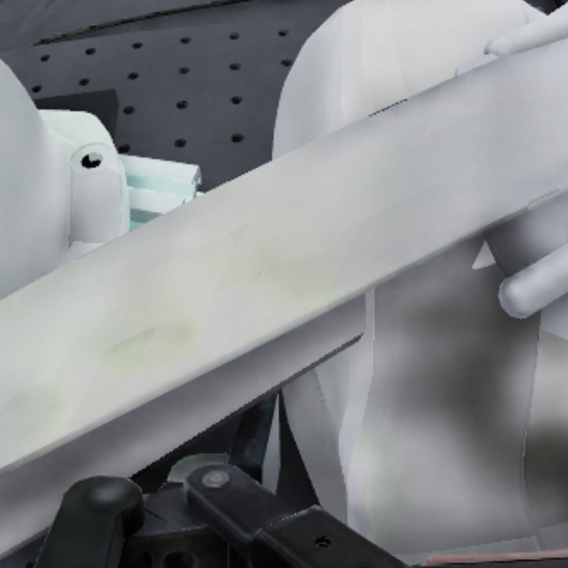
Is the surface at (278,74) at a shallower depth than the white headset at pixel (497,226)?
No.
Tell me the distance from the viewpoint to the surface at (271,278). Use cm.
About 12.1 cm.
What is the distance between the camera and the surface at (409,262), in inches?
About 4.9 in.
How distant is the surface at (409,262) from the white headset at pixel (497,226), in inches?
About 1.0 in.
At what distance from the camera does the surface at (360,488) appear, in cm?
About 11.5 cm.
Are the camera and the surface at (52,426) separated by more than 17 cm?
No.
